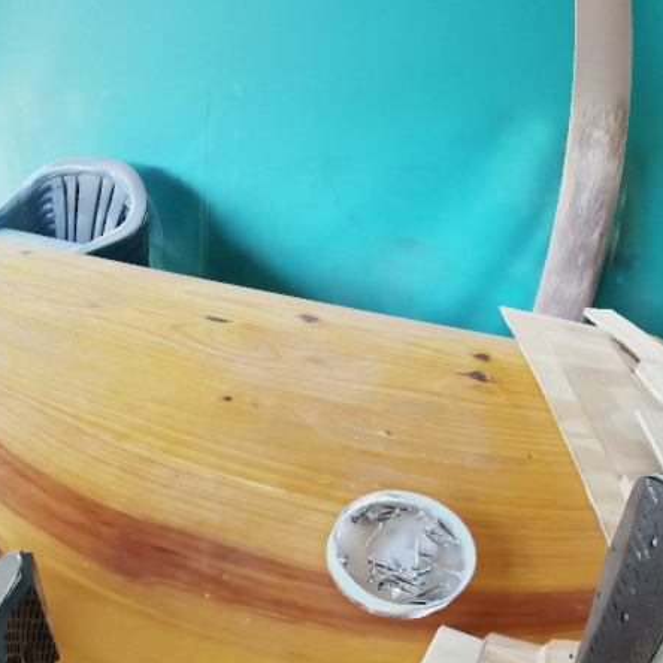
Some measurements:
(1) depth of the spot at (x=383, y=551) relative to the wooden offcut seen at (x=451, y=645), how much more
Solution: 6.2 centimetres.
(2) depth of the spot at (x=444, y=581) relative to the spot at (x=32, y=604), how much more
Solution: 15.9 centimetres.
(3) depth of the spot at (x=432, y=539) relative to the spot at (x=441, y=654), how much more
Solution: 7.5 centimetres.
